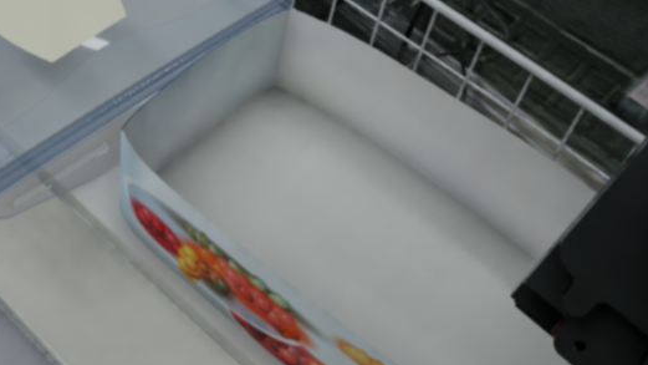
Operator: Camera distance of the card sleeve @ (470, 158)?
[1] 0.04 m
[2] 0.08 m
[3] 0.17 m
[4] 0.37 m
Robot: 4
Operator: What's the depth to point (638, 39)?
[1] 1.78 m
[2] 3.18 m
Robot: 1
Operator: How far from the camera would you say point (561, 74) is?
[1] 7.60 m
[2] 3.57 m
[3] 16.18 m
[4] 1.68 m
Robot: 4
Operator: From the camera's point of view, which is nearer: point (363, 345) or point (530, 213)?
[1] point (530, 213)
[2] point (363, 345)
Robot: 2
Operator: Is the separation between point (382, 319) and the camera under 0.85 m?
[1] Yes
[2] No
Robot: 1
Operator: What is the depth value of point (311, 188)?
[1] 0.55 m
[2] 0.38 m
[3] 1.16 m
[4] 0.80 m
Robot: 2
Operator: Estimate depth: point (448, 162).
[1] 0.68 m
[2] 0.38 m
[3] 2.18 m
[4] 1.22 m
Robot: 2
